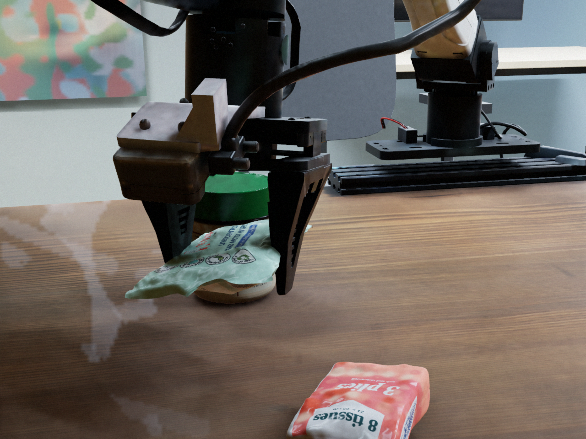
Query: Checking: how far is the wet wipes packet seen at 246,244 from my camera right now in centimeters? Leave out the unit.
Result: 44.1
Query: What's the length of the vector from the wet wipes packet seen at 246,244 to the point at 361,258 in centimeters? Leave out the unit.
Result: 22.9
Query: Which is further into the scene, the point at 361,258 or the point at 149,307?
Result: point at 361,258
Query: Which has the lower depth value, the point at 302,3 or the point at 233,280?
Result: point at 233,280
